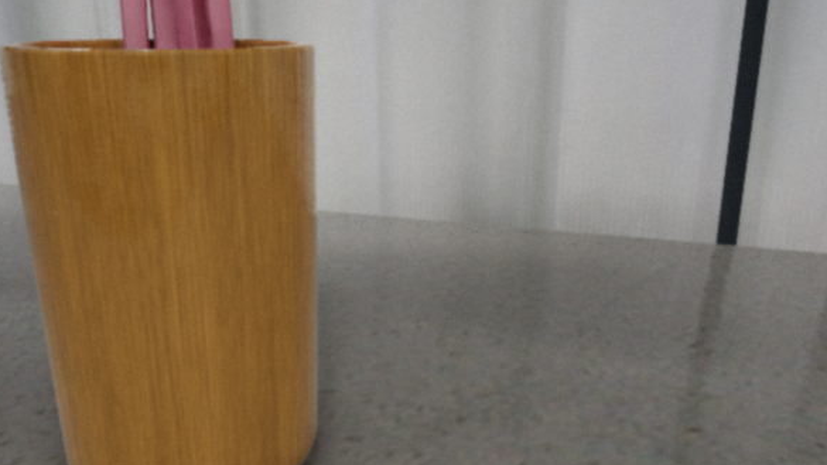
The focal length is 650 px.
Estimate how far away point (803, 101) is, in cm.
40.5
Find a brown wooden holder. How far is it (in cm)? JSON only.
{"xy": [146, 144], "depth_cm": 14.8}
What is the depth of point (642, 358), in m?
0.271
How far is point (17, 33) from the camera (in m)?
0.565
